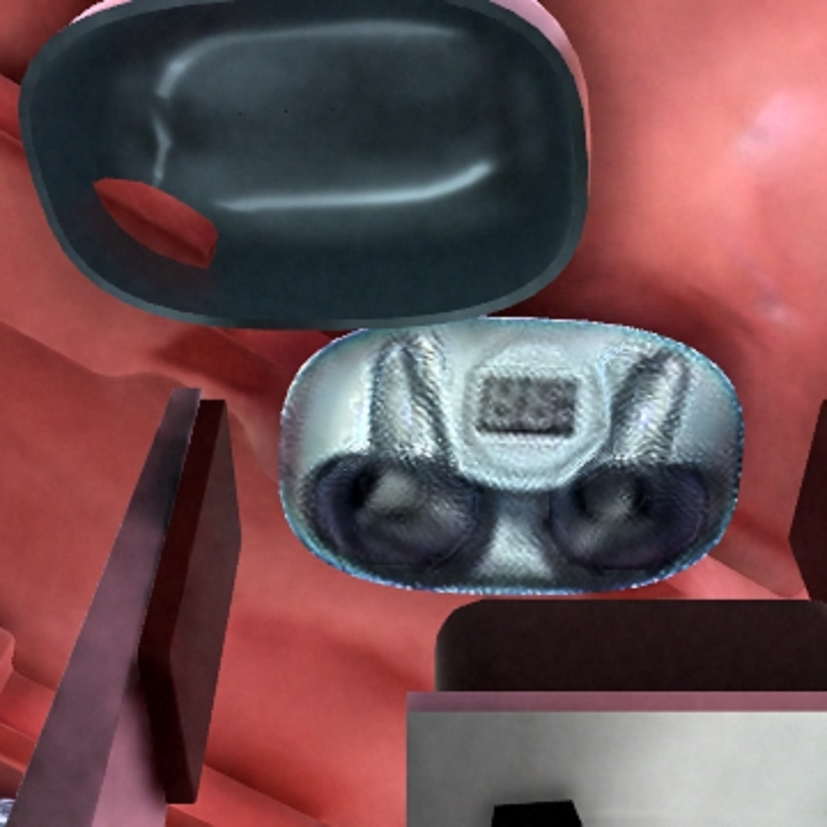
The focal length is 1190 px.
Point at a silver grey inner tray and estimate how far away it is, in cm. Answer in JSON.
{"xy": [428, 442], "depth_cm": 15.1}
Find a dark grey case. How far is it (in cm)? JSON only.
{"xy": [435, 159], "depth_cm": 14.7}
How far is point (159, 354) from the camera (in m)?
0.161
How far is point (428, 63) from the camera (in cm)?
14.1
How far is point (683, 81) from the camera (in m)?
0.138
